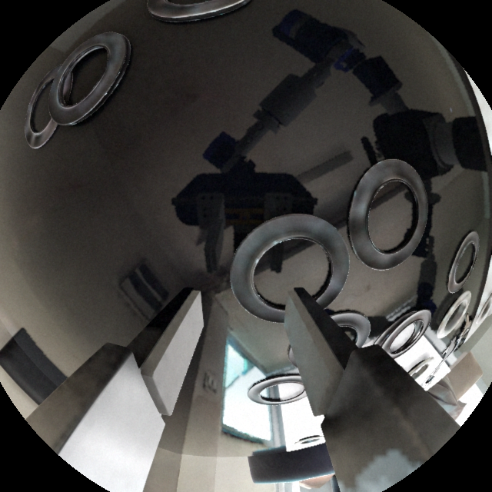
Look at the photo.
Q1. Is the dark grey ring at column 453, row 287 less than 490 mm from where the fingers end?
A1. Yes

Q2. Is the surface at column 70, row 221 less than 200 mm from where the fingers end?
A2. Yes

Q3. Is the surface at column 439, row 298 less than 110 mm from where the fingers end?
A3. No

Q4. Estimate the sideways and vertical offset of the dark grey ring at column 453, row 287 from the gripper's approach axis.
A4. Right by 205 mm / down by 18 mm

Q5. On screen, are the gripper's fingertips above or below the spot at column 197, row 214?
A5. Below

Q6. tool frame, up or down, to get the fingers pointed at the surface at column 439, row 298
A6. Down

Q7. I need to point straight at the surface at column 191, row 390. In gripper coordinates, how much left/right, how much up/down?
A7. Left by 52 mm / down by 124 mm

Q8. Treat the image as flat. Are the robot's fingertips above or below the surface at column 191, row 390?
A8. Above

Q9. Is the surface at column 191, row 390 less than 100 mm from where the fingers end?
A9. No

